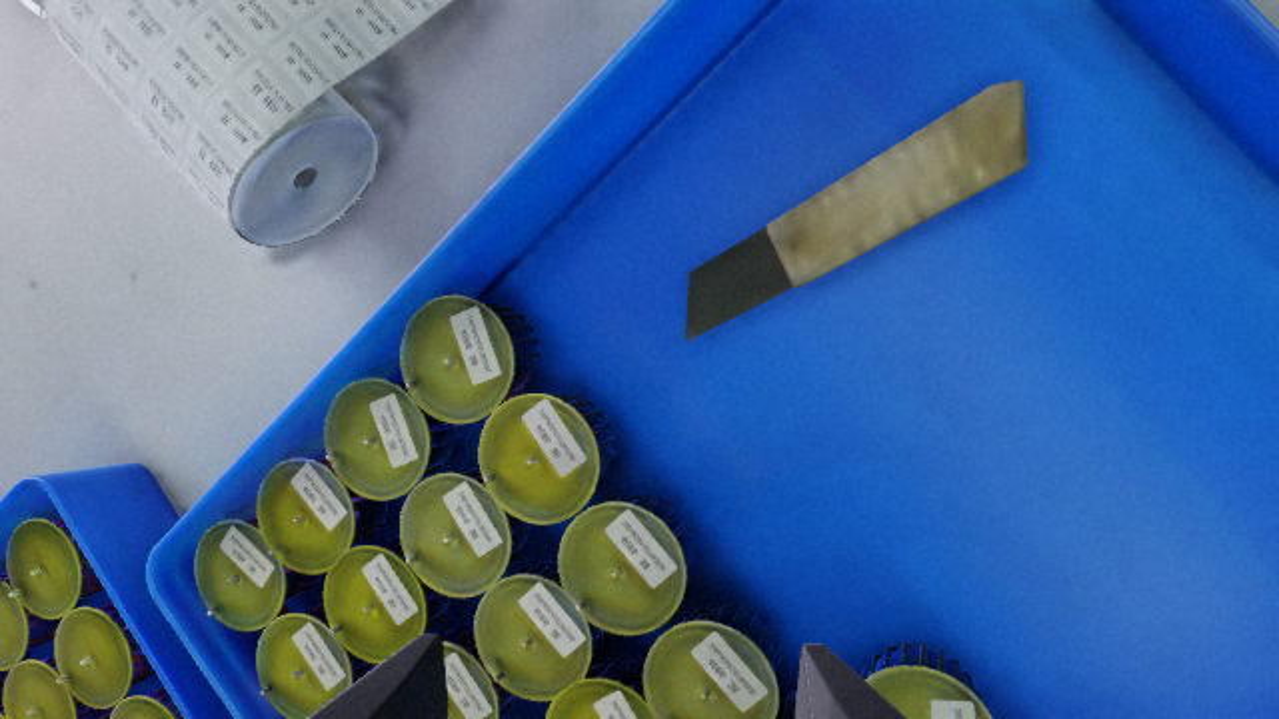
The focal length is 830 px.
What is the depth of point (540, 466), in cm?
22.5
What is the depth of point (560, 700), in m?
0.229
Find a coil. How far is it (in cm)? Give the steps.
Pixel: (536, 466)
Edges: (507, 511), (577, 395)
Size in pixels = sqrt((577 - 507)^2 + (511 - 395)^2) = 135 px
True size ≈ 3.8 cm
Depth = focal length * true size / size in pixels = 830 * 3.8 / 135 = 23.4 cm
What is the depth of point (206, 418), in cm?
30.0
